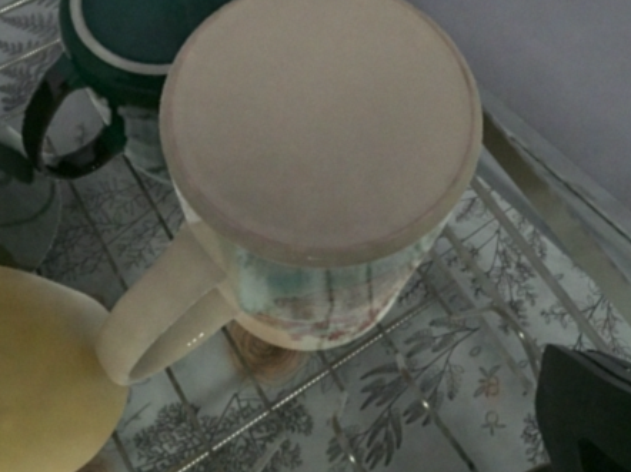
I need to know: is the beige cup located at 291,157 over 20 cm from the camera? (yes/no) No
i need the depth for the point at 109,168 29.0 cm
Check: the point at 69,120 nearer than 10 cm to camera? (yes/no) No
Kindly provide the distance between the beige cup located at 291,157 and the point at 219,469. 16.1 cm
So how far away from us is the point at 172,274 in this picture? 15.7 cm
